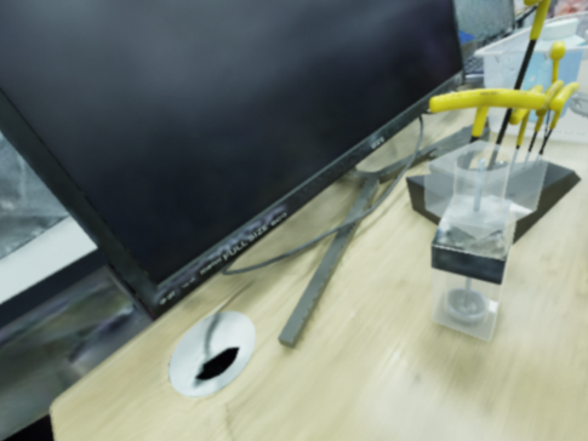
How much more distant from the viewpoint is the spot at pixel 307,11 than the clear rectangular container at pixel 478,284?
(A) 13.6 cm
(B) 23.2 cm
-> (A) 13.6 cm
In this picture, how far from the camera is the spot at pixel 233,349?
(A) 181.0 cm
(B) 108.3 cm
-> (B) 108.3 cm
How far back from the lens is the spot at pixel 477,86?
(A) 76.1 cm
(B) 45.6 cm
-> (A) 76.1 cm
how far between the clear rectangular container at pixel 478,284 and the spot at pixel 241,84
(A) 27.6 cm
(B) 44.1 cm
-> (A) 27.6 cm
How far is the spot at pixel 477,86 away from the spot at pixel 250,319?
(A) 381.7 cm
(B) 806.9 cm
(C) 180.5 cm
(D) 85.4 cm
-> (D) 85.4 cm
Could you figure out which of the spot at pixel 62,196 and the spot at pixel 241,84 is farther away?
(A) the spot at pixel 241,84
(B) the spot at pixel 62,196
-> (A) the spot at pixel 241,84
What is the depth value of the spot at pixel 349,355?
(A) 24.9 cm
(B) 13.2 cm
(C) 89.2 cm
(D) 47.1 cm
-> (A) 24.9 cm
